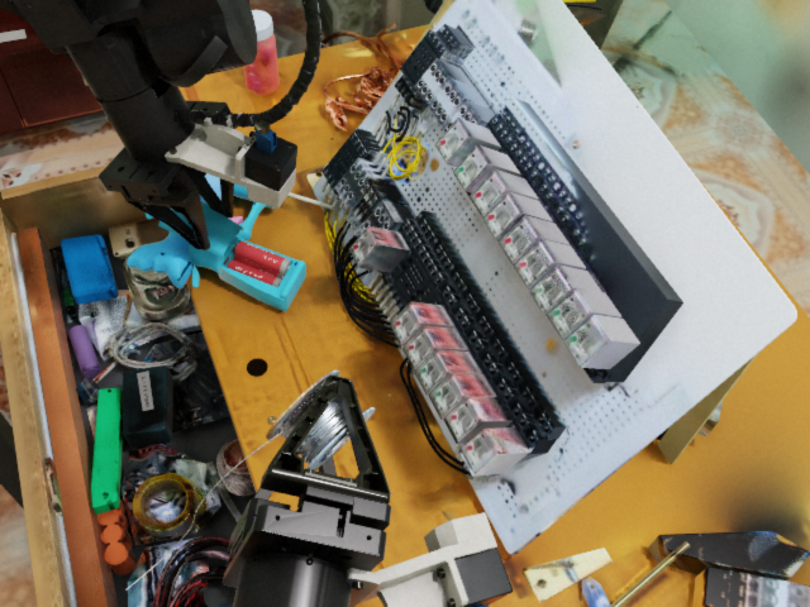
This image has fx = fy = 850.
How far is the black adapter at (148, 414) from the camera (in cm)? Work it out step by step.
Real size ~ 7.3 cm
Endpoints: (148, 368), (148, 445)
Size in the image = 445 - 368 = 77 px
Distance = focal length * real size / size in the image = 850 * 7.3 / 77 = 80.6 cm
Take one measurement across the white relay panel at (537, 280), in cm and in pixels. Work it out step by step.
Real size ~ 39.7 cm
Endpoints: (389, 85), (675, 461)
Size in the image = sqrt((675 - 389)**2 + (461 - 85)**2) = 472 px
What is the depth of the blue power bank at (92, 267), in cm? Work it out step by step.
Real size ~ 4.5 cm
Endpoints: (67, 274), (109, 263)
Size in the image = sqrt((109 - 67)**2 + (274 - 263)**2) = 43 px
Distance = focal length * real size / size in the image = 850 * 4.5 / 43 = 89.0 cm
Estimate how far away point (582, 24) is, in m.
1.00
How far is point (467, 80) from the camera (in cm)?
69.7
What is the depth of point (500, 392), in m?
0.62
